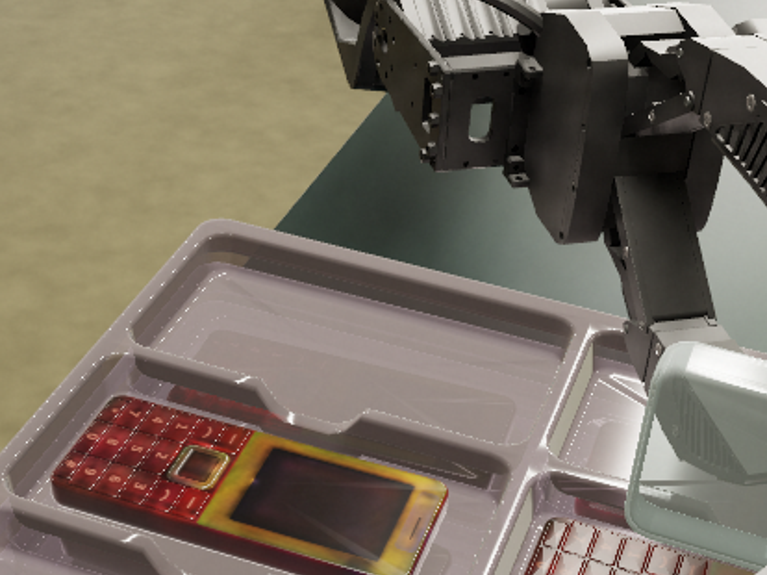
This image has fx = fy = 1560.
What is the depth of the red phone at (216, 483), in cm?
56.4
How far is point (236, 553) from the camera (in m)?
0.531
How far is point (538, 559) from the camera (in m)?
0.525
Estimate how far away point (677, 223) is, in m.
0.540
